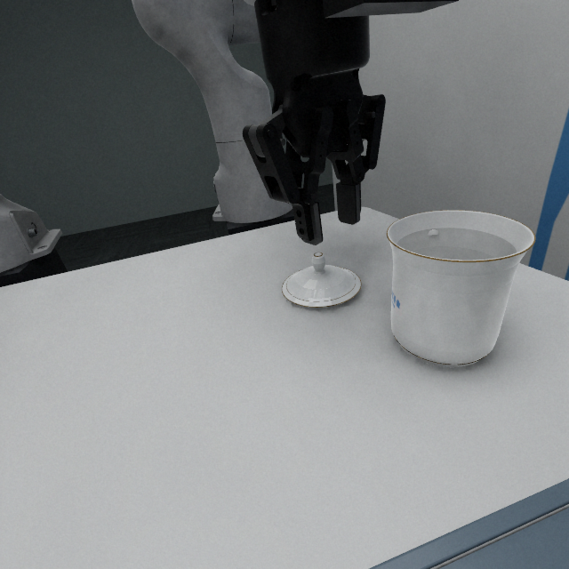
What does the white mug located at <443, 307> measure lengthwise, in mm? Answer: Around 123 millimetres.
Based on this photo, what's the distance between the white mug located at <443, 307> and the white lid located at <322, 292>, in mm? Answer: Around 138 millimetres.
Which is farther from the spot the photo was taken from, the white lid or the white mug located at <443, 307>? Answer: The white lid.
